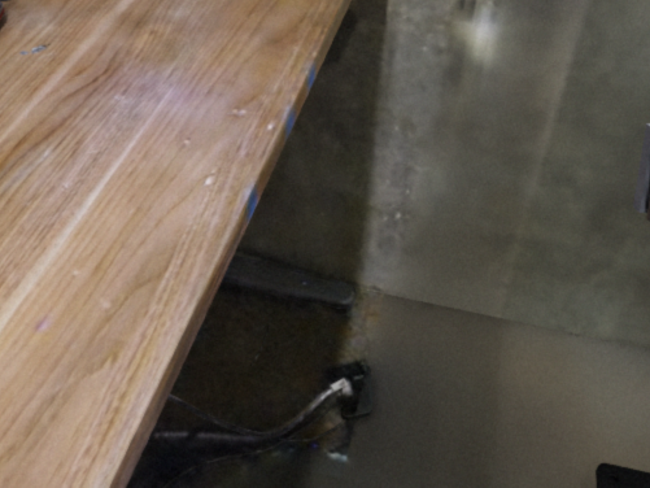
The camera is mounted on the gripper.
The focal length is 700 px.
Operator: Is the spot at <40, 286> rightward of where the gripper currently is?
Robot: no
Operator: What's the distance from the claw tips to the spot at <20, 369> (cm)? Roughly is fine. Reply in plain English.
Robot: The spot at <20, 369> sits 37 centimetres from the gripper's fingertips.
Operator: to get to the spot at <125, 465>, which way does the gripper go and how far on each axis
Report lengths in cm. Roughly is fine. Reply in plain English.
Robot: The fingertips will meet the spot at <125, 465> after a gripper-frame move of 9 centimetres left, 24 centimetres down and 20 centimetres forward.
